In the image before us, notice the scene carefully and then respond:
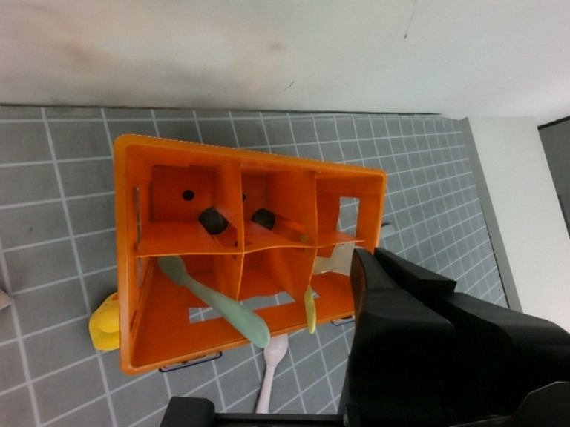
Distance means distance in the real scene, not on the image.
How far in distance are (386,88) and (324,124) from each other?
5.01 inches

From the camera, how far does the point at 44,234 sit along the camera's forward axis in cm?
20.2

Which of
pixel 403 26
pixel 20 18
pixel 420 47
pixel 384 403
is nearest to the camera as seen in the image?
pixel 384 403

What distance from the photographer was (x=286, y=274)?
22.3 centimetres

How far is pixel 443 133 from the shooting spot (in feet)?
1.852

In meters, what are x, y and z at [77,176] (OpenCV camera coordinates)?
(-0.212, -0.038, 0.219)

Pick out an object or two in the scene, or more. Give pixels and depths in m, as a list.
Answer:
- green cutlery [179, 274]: 0.222 m
- orange cutlery holder [307, 204]: 0.187 m
- yellow cutlery [309, 304]: 0.170 m

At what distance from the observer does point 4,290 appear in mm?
187

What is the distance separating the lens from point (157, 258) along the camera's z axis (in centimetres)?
23.2

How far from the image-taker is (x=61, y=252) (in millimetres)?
206

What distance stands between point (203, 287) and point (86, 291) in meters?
0.131

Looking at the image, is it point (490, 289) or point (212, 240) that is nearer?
point (212, 240)

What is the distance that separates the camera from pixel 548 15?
29.2 cm

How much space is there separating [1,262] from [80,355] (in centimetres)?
10.7

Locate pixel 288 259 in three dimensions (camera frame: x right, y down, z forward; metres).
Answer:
(0.003, 0.046, 0.218)

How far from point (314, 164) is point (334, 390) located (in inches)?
13.45

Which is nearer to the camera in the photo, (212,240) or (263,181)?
(212,240)

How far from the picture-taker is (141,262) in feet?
0.542
